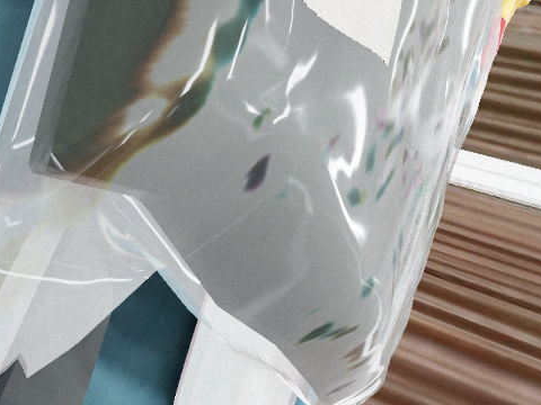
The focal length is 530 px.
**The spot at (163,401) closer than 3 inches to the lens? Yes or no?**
no

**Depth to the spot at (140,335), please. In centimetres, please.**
12.7

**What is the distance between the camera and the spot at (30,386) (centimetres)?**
6.9

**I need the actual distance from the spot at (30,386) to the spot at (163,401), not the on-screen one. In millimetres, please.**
83

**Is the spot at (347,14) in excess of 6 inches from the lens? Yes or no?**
no

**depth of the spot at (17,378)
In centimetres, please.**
6.5

